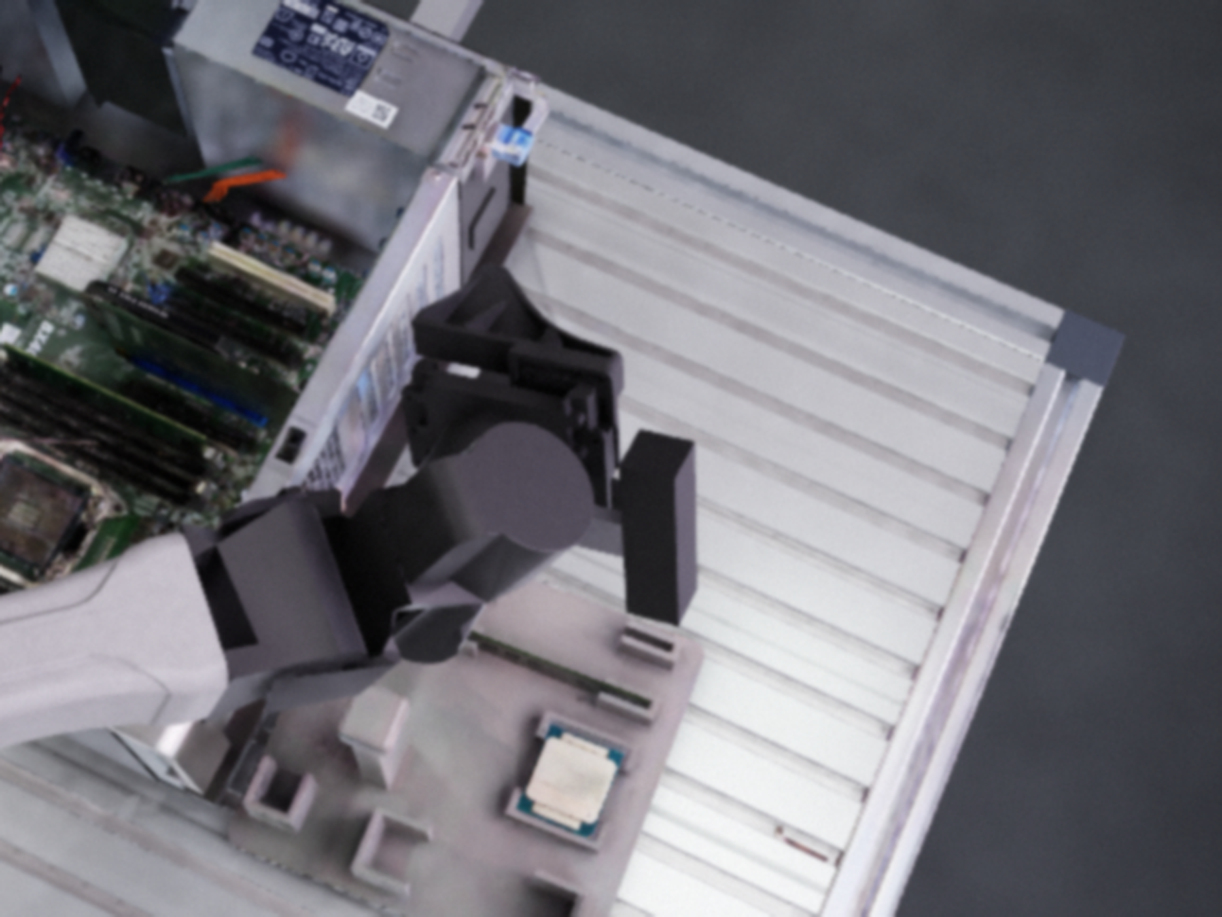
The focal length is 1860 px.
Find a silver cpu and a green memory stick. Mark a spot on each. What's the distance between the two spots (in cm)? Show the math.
Silver cpu: at (565, 786), depth ≈ 105.2 cm
Green memory stick: at (580, 678), depth ≈ 106.2 cm
Gap across the image ≈ 6.1 cm
Depth gap = 106.2 − 105.2 = 1.0 cm
Straight-line distance = √(gap across the image² + depth gap²) = √(6.1² + 1.0²) = 6.2 cm
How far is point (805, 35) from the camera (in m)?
2.189
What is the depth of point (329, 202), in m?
1.130
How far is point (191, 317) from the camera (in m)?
1.126
